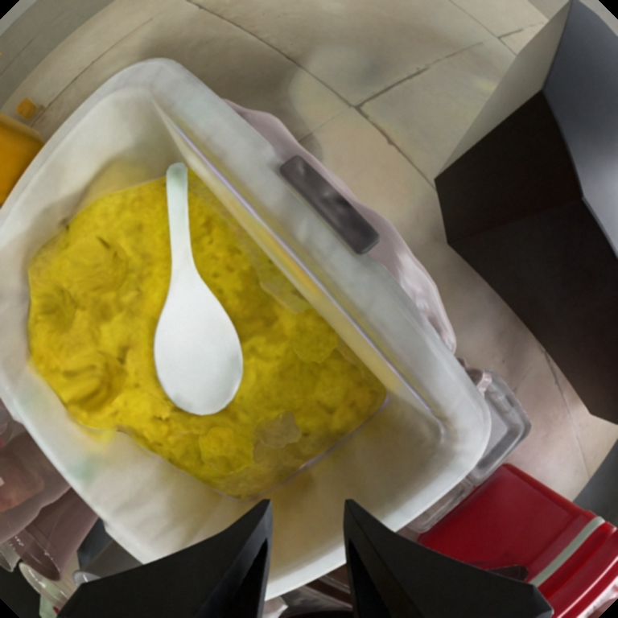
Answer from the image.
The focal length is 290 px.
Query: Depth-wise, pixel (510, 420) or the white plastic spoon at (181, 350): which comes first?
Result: From the camera's viewpoint, the closer of pixel (510, 420) and the white plastic spoon at (181, 350) is the white plastic spoon at (181, 350).
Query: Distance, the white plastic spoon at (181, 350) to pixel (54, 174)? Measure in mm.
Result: The distance of the white plastic spoon at (181, 350) from pixel (54, 174) is about 156 mm.
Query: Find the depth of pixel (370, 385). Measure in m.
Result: The depth of pixel (370, 385) is 0.222 m.
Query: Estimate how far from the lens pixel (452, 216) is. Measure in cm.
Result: In this image, the depth of pixel (452, 216) is roughly 30.5 cm.
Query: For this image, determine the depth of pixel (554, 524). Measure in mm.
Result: Pixel (554, 524) appears at a camera distance of 203 mm.
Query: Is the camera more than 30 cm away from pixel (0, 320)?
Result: No
